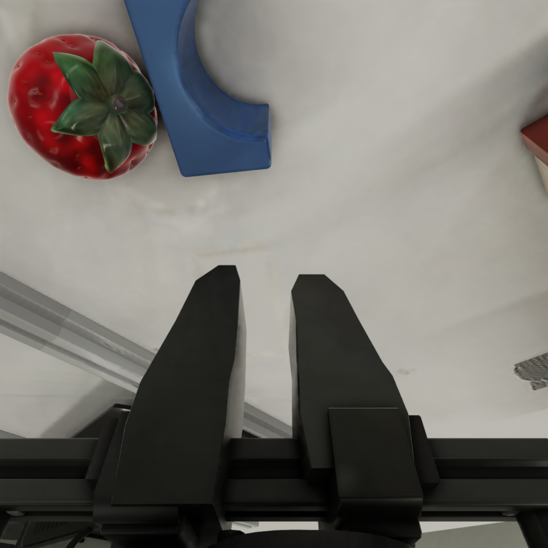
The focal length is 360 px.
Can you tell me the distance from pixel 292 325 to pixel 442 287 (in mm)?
142

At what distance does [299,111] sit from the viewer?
13.2 centimetres

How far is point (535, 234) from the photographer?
17.1 centimetres

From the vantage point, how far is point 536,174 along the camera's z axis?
149 mm

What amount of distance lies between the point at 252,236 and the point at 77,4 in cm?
10.2

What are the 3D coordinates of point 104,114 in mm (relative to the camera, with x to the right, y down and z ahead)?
(-47, -44, 100)

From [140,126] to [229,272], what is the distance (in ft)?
0.189

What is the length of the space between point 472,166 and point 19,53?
16.8cm

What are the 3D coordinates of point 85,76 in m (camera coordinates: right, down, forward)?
(-0.049, -0.051, 0.095)

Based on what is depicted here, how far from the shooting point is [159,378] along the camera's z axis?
0.204 ft

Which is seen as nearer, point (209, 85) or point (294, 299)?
point (294, 299)

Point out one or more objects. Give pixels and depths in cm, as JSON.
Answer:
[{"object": "red strawberry", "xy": [60, 91], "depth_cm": 9.3}, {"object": "blue block", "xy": [211, 124], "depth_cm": 10.5}]

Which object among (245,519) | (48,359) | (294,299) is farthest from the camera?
(48,359)

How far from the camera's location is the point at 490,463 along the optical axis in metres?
0.063

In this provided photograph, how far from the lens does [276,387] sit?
0.272 meters

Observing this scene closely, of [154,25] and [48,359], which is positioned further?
[48,359]

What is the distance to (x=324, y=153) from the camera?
0.470 ft

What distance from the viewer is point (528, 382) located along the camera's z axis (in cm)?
26.6
